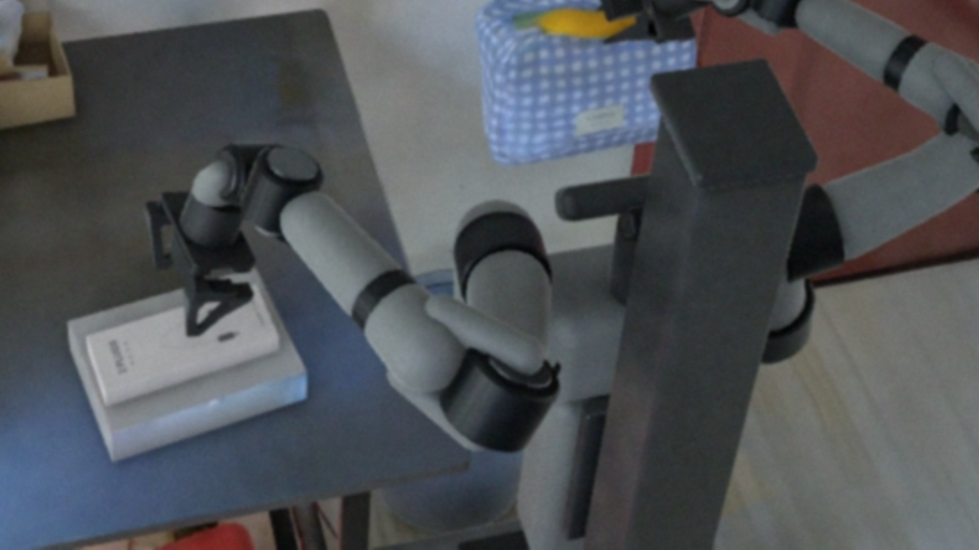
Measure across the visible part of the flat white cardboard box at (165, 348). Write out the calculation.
Real span ≈ 17.9 cm
Edges: (95, 371), (269, 315)
Span in pixels = √((269 - 95)² + (371 - 315)²) = 183 px
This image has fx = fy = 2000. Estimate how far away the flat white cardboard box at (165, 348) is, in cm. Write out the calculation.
Depth = focal length × real span / span in pixels = 2000 × 17.9 / 183 = 195.6 cm
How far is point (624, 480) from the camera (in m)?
1.96
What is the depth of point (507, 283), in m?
1.82
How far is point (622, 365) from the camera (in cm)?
191.5
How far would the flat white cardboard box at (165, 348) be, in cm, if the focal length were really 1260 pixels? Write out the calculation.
Depth = focal length × real span / span in pixels = 1260 × 17.9 / 183 = 123.2 cm
